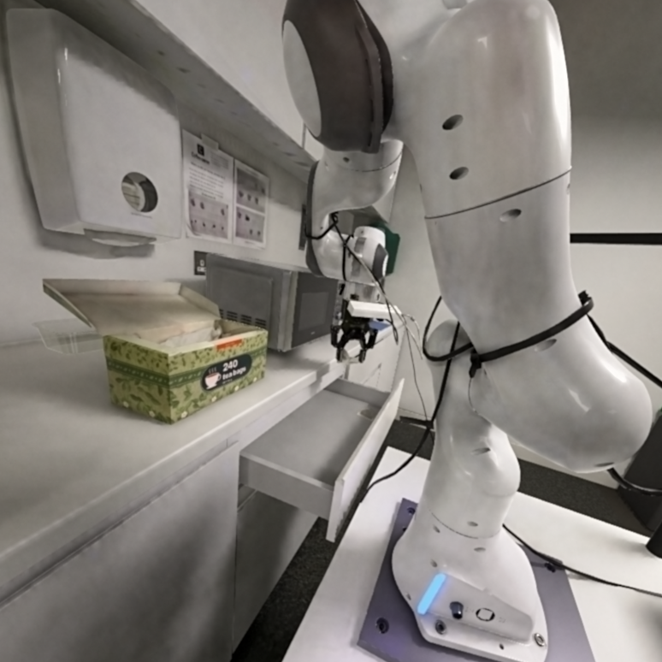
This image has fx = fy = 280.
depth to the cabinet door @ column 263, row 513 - 27.8 inches
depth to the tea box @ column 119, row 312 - 23.3 inches
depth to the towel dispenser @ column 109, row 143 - 28.9 inches
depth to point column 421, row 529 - 12.9 inches
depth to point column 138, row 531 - 15.6 inches
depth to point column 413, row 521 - 14.1 inches
